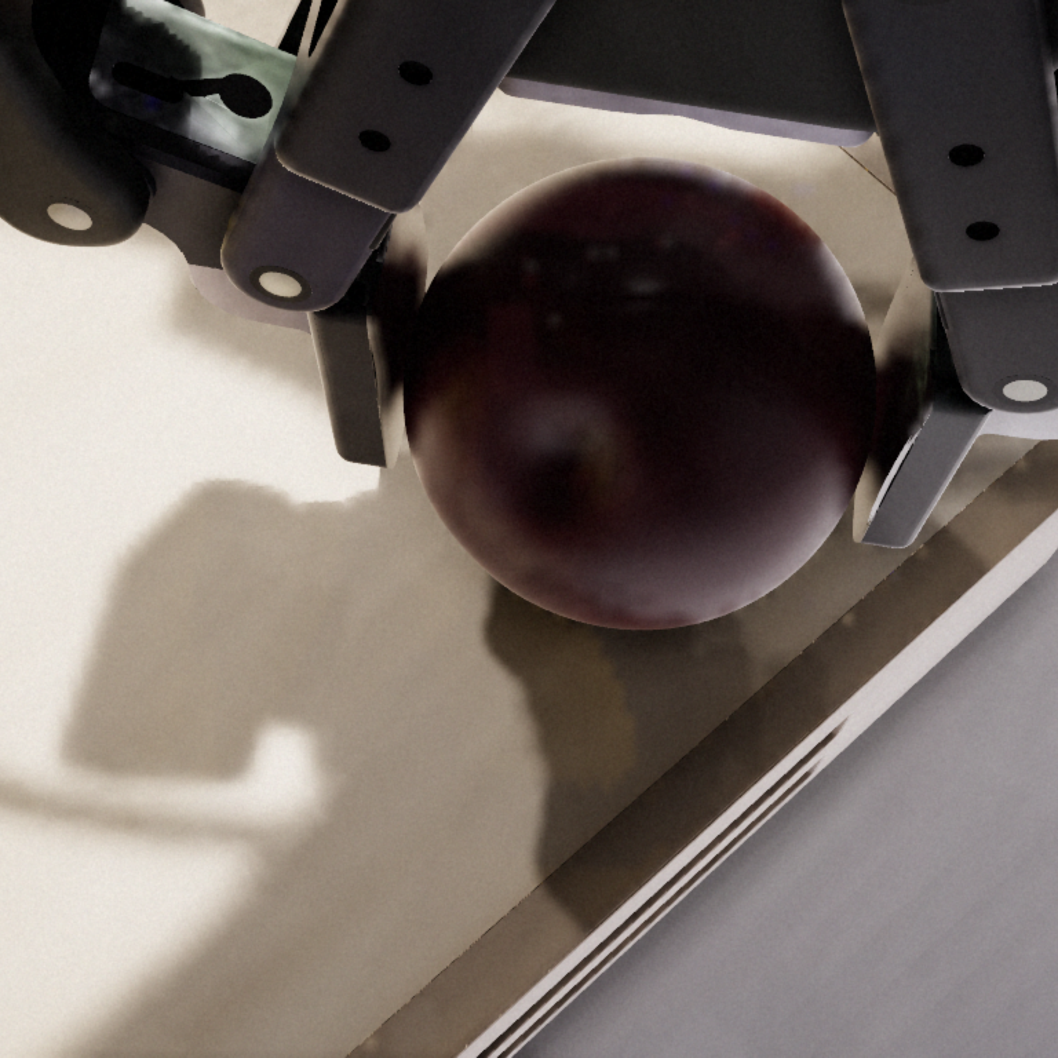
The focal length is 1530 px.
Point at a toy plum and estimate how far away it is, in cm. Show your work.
Position in the image: (620, 436)
Edge pixels: (403, 393), (875, 393)
Span in pixels = 875 - 403 = 472 px
Actual span ≈ 5.1 cm
Distance from the camera = focal length · actual span / span in pixels = 1530 · 5.1 / 472 = 16.5 cm
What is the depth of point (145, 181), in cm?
13.8
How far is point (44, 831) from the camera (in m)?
0.187
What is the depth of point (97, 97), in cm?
13.6
